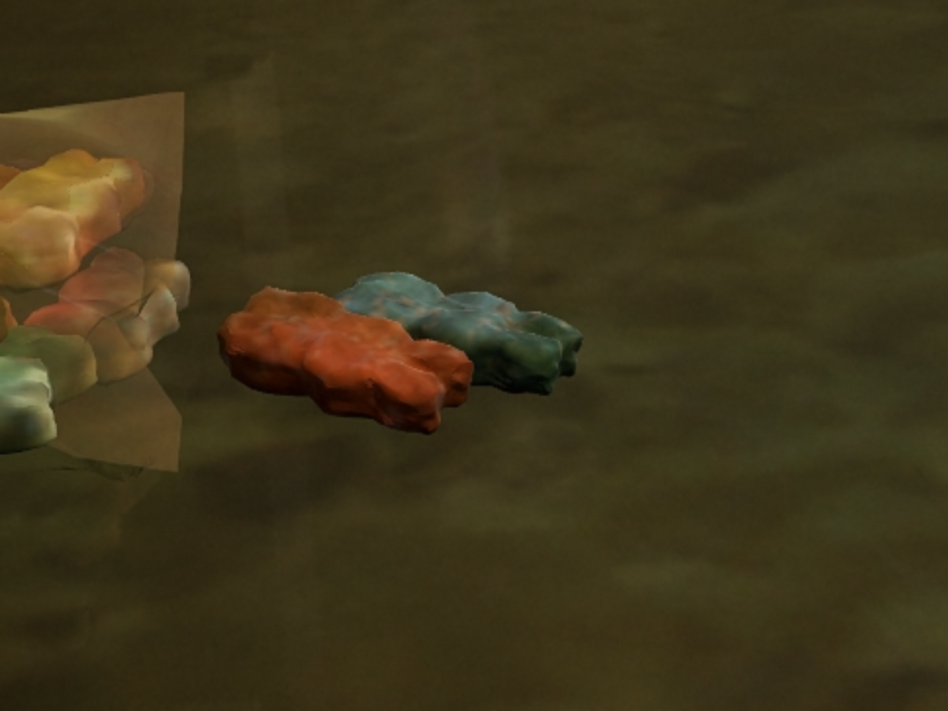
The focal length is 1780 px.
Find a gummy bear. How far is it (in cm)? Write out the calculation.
Location: (514, 339)
Edges: (343, 289), (575, 373)
Apparent size = √((575 - 343)² + (373 - 289)²) = 247 px
Physical size ≈ 3.1 cm
Depth = focal length · physical size / apparent size = 1780 · 3.1 / 247 = 22.3 cm
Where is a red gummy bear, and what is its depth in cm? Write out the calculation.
Location: (320, 361)
Edges: (225, 320), (463, 402)
Apparent size = √((463 - 225)² + (402 - 320)²) = 252 px
Physical size ≈ 3.1 cm
Depth = focal length · physical size / apparent size = 1780 · 3.1 / 252 = 21.9 cm
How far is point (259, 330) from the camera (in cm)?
20.9
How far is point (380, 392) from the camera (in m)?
0.20
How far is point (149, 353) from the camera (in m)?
0.21
